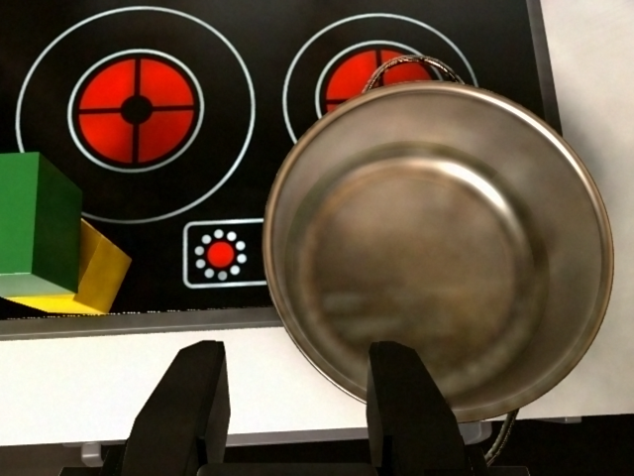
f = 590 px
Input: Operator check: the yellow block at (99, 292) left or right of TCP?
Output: left
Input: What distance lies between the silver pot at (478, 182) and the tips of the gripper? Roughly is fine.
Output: around 14cm
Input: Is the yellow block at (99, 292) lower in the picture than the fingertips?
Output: no
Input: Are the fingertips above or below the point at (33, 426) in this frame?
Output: above
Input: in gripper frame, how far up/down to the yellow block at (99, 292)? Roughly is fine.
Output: 2cm down
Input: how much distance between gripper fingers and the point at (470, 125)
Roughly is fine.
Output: around 13cm
